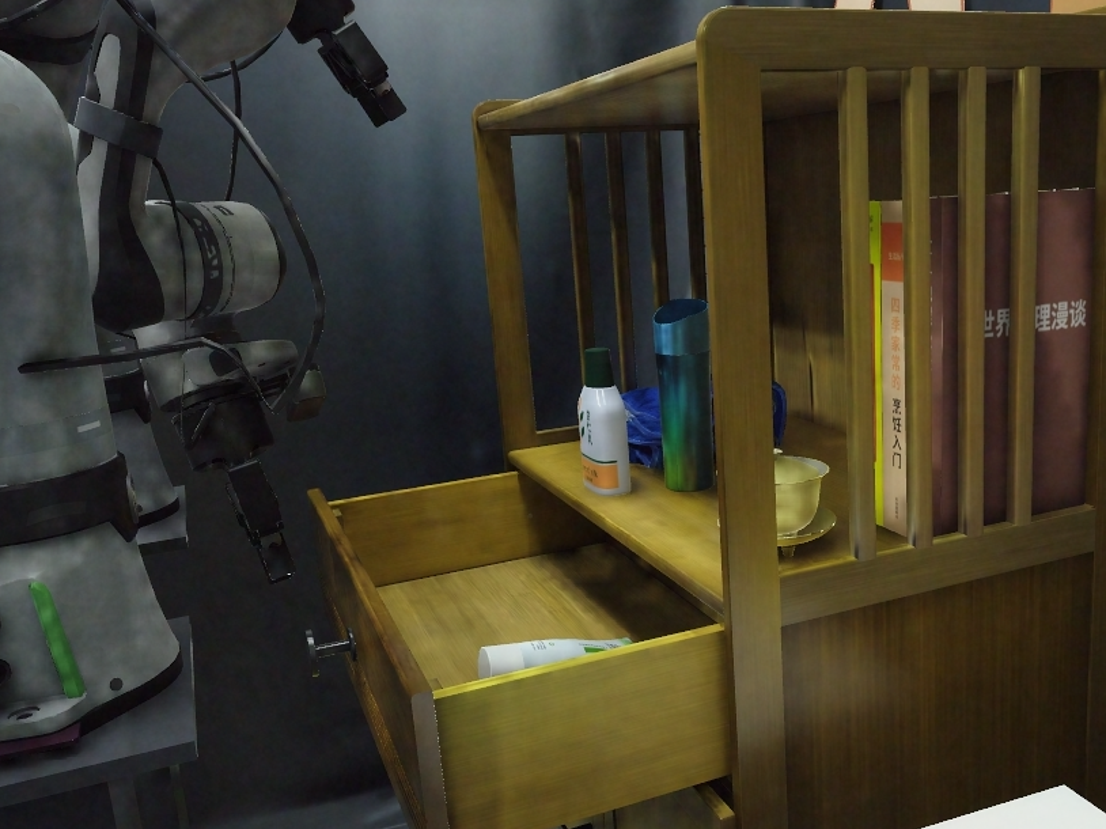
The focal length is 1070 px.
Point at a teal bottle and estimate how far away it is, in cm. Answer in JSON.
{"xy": [686, 426], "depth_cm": 111.5}
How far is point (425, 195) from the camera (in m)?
1.852
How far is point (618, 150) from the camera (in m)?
1.354
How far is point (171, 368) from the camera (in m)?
0.940
